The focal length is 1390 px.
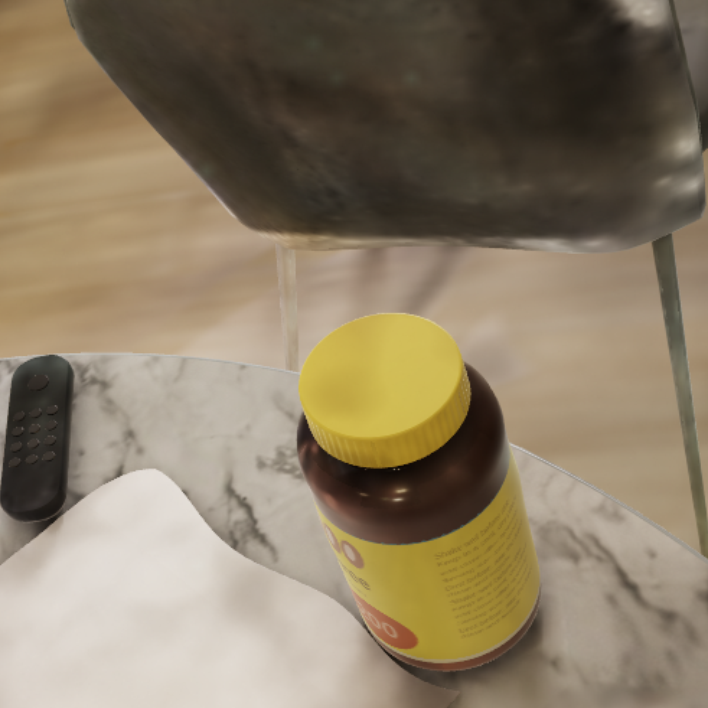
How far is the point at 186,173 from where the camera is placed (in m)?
2.035

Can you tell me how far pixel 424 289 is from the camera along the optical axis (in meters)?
1.775

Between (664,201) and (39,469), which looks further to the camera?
(664,201)

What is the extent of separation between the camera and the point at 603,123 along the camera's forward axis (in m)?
1.039

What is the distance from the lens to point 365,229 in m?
1.208

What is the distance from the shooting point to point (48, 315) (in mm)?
1906

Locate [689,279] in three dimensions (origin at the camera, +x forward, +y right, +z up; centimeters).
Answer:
(168.8, 39.4, 8.7)

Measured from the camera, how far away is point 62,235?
2009mm

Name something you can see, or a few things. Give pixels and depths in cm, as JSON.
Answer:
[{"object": "chair", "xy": [449, 133], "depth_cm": 103.5}, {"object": "white paper", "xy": [192, 702], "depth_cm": 61.6}]

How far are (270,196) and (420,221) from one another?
5.07 inches

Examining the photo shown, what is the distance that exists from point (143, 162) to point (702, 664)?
5.314 feet

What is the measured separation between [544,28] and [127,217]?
3.779ft

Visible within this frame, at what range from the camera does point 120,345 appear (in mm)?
1834

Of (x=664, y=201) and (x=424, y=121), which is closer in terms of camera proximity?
(x=424, y=121)

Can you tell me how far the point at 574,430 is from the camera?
1.581 m

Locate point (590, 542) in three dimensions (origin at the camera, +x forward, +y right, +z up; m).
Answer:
(0.627, 0.105, -0.084)

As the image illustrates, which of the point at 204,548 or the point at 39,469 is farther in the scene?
the point at 39,469

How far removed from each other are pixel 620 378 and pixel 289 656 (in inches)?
41.41
